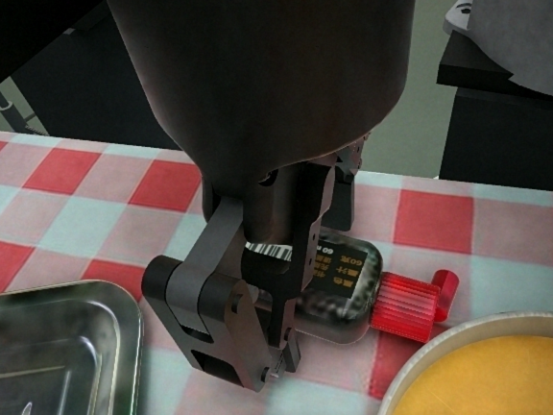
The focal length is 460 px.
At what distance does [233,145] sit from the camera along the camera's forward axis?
10.9 centimetres

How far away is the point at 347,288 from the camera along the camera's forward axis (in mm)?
199

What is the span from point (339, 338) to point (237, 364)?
0.263 ft

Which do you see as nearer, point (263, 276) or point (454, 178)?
point (263, 276)

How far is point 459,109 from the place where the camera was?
32.4 cm

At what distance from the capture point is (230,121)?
4.07 inches

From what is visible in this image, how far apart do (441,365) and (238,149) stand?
108mm

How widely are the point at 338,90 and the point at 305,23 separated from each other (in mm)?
18

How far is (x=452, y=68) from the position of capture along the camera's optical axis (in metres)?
0.314

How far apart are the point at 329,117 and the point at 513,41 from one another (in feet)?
0.823

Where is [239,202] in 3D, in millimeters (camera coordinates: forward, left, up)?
(129, 10, 1)

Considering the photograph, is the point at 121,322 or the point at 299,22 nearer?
the point at 299,22

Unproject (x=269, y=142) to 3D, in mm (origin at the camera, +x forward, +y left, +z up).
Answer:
(107, 2, 15)

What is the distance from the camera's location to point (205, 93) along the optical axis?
99mm

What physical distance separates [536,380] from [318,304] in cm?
8.4

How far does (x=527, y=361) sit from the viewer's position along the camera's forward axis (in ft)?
0.515

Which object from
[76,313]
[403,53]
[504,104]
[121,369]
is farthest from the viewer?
[504,104]

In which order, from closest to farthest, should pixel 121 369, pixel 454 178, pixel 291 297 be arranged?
pixel 291 297, pixel 121 369, pixel 454 178

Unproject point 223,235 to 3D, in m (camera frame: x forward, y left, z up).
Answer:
(0.123, 0.014, -0.008)

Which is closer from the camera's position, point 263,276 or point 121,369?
point 263,276

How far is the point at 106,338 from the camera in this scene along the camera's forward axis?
0.729ft

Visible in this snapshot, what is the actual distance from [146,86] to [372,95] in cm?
5.5

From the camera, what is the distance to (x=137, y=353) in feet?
0.682
